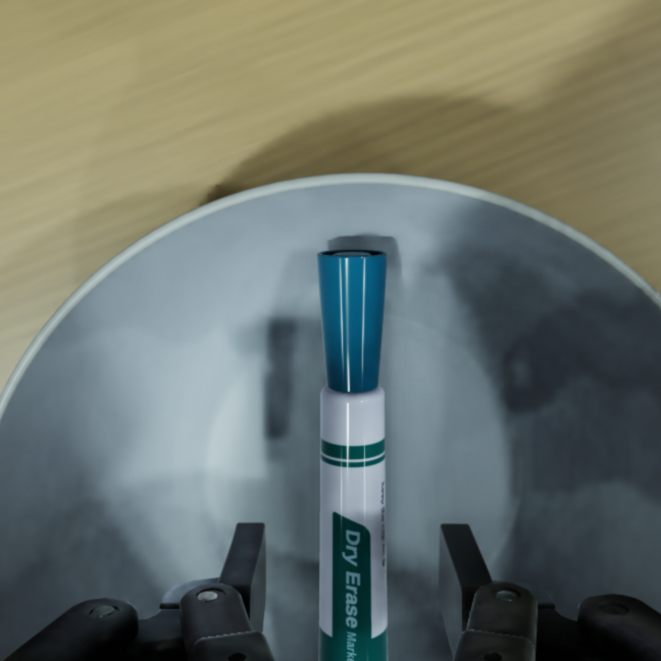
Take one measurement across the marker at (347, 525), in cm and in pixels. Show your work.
Physical size ≈ 1.7 cm
Edges: (320, 525), (385, 525)
Apparent size = 385 − 320 = 65 px
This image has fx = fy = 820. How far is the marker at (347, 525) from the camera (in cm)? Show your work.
Distance = focal length × physical size ÷ apparent size = 820 × 1.7 ÷ 65 = 21.4 cm
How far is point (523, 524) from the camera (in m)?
0.237
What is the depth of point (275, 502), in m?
0.238
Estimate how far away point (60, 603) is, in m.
0.204
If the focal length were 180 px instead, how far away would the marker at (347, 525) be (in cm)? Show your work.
Distance = focal length × physical size ÷ apparent size = 180 × 1.7 ÷ 65 = 4.7 cm
